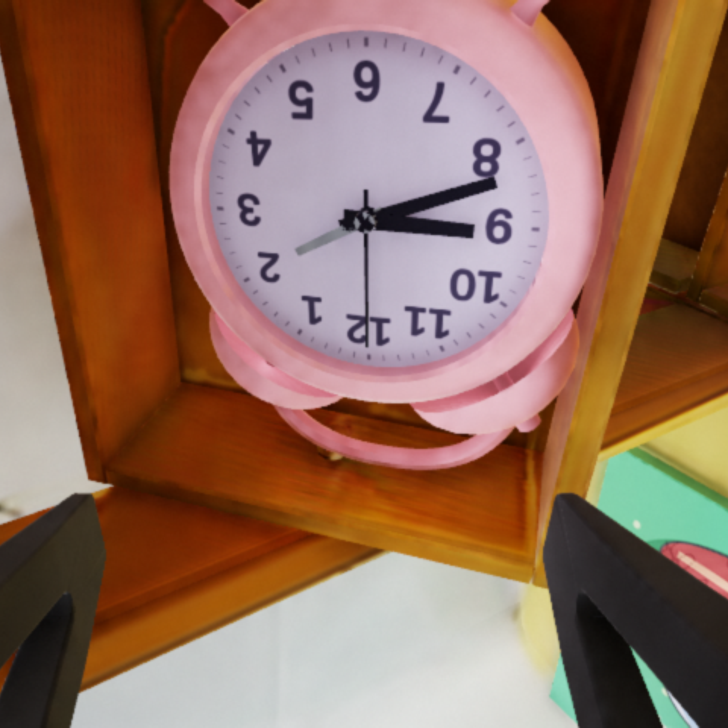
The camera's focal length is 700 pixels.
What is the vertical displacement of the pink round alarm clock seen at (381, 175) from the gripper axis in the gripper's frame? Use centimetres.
Up: 3.8 cm.
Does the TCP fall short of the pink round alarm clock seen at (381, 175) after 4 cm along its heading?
Yep.
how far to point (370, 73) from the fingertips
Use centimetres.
8.2 cm.
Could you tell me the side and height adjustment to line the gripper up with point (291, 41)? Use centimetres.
Left: 0.6 cm and up: 6.3 cm.
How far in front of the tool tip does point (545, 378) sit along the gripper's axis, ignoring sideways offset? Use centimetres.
4.7 cm.
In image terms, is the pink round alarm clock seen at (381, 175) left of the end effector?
Nope.
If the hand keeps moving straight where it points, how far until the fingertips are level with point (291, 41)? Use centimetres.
5.9 cm.
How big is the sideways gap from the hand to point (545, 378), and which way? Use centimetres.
Right: 4.8 cm.
